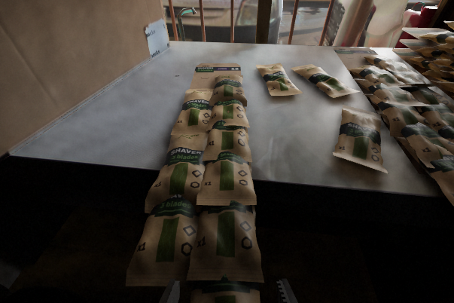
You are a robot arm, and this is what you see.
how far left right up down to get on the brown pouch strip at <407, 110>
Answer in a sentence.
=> Adjust 28.7 centimeters right and 15.1 centimeters up.
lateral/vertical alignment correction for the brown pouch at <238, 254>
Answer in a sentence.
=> Correction is 0.8 centimeters right and 0.0 centimeters up.
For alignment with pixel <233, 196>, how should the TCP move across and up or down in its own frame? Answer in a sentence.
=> The gripper should go 0.4 centimeters right and 4.1 centimeters up.
